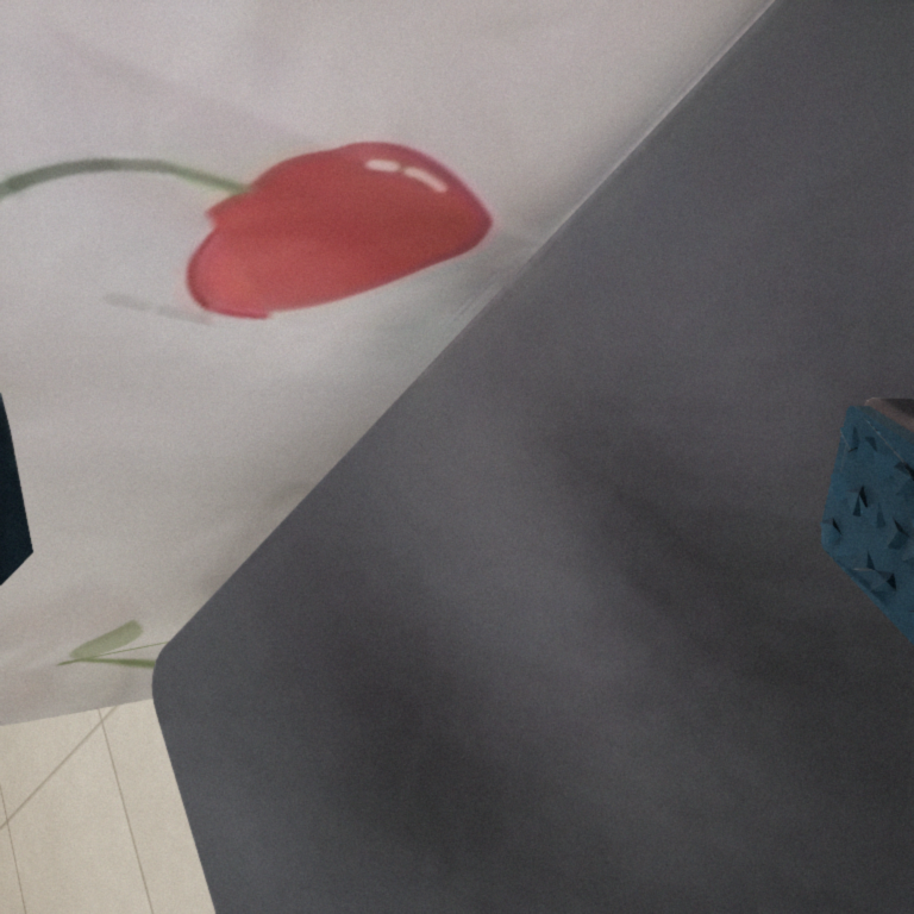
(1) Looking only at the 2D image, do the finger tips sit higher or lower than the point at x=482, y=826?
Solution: Higher.
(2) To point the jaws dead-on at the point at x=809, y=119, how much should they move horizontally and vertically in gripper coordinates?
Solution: Right: 107 mm and up: 42 mm.
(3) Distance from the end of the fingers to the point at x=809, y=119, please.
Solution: 195 mm.
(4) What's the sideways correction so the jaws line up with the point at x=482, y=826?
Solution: Right: 15 mm.
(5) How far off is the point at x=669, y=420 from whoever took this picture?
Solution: 249 mm.
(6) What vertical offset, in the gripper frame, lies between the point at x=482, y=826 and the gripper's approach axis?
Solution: Down: 189 mm.
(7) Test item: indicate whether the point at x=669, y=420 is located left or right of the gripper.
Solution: Right.
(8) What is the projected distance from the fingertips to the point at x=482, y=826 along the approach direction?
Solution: 129 mm.
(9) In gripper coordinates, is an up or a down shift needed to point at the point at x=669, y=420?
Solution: Down.
